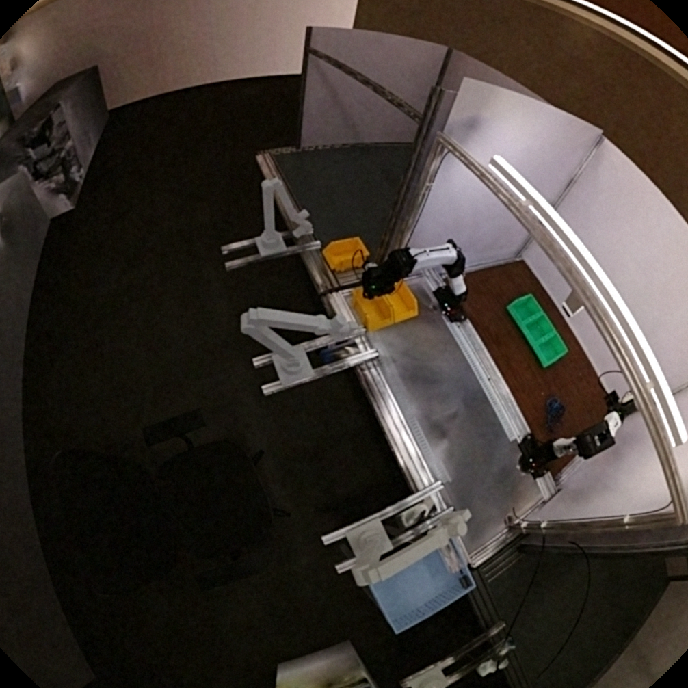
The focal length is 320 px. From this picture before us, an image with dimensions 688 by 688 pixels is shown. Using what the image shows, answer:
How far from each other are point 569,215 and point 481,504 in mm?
1541

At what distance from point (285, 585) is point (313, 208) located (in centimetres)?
209.4

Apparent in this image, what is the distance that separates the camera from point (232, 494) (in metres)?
1.164

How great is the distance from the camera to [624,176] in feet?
3.098

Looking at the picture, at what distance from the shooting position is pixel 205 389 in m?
1.834

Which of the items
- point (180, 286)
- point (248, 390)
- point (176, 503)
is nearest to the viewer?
point (176, 503)

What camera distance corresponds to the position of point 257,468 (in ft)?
5.491

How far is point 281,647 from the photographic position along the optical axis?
3.864 feet

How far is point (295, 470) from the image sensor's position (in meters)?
1.704

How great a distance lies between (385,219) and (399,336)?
749 millimetres

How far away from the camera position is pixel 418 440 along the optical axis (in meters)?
1.117

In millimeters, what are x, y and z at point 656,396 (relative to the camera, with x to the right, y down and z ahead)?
(737, 124, 479)

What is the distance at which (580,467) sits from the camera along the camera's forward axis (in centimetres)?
115.1

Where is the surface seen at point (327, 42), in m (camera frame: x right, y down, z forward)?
(-0.097, -1.785, 1.274)

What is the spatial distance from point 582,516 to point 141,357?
2490 millimetres

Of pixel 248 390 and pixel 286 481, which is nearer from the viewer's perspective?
pixel 286 481

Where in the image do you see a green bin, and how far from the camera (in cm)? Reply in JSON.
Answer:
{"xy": [548, 353], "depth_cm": 140.6}

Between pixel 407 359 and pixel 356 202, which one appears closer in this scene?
pixel 407 359
